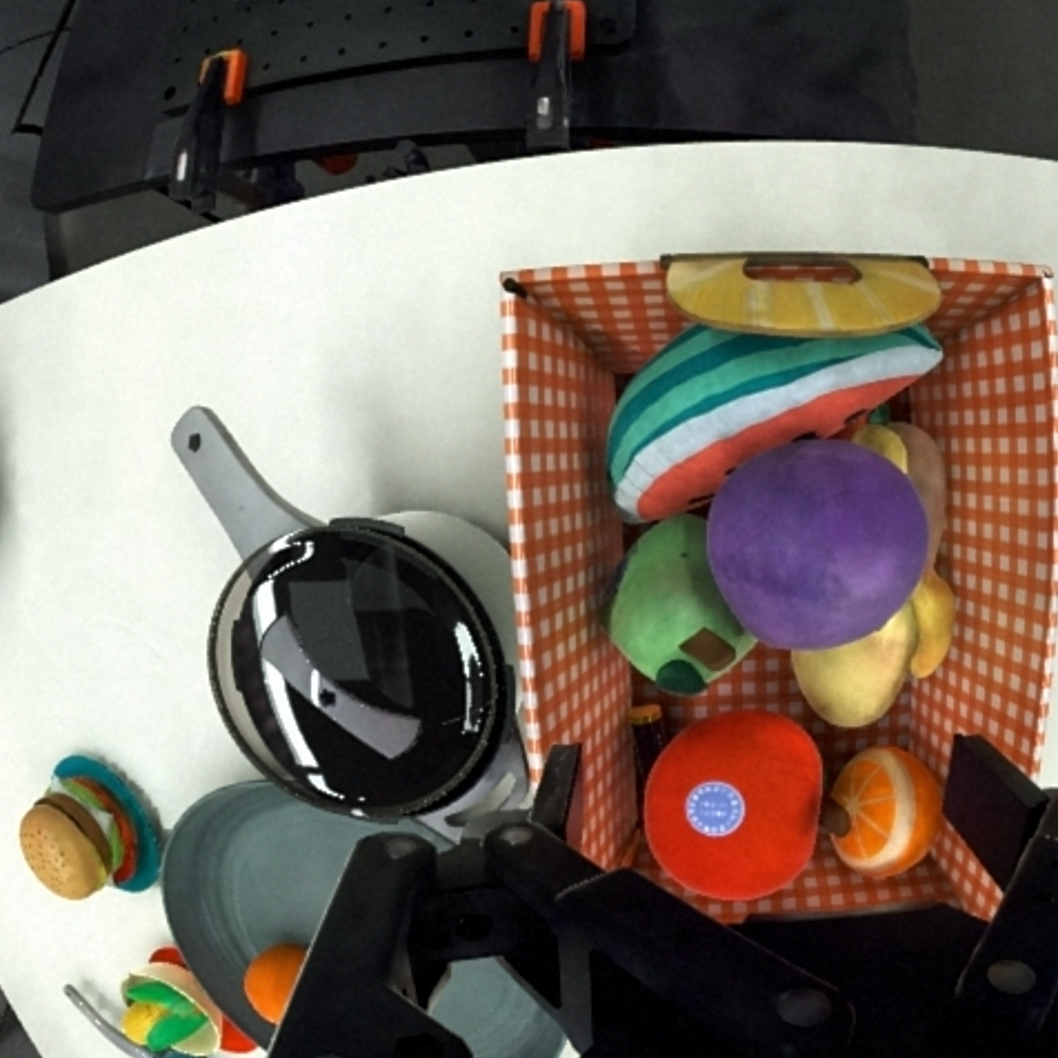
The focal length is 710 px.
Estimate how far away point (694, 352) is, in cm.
20.9
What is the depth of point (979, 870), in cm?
23.8
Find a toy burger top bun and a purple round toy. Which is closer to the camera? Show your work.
Toy burger top bun: pixel (78, 879), depth ≈ 29.8 cm
Purple round toy: pixel (792, 512), depth ≈ 18.3 cm
Comparison: 18.3 < 29.8
Closer: purple round toy
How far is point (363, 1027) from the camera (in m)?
0.062
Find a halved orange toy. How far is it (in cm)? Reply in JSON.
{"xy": [876, 810], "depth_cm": 26.0}
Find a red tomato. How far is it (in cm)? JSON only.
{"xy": [756, 832], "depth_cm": 23.2}
